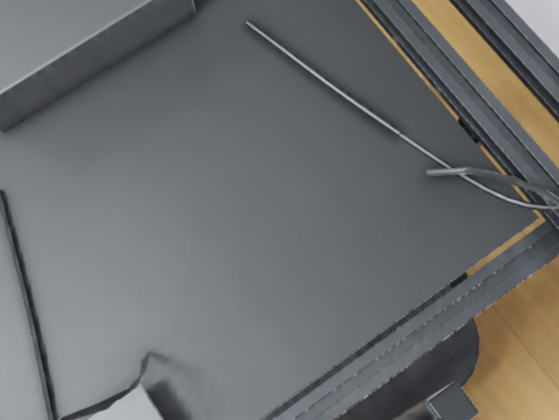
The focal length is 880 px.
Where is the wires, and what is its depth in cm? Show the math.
Position in the image: (303, 66)
Edges: (246, 23), (399, 134)
Span in pixels = √((399 - 246)² + (134 - 23)²) = 189 px
Actual span ≈ 19.0 cm
Depth = focal length × actual span / span in pixels = 880 × 19.0 / 189 = 88.5 cm
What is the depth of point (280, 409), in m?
1.296
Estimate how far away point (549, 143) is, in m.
1.619
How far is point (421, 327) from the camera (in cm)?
77.8
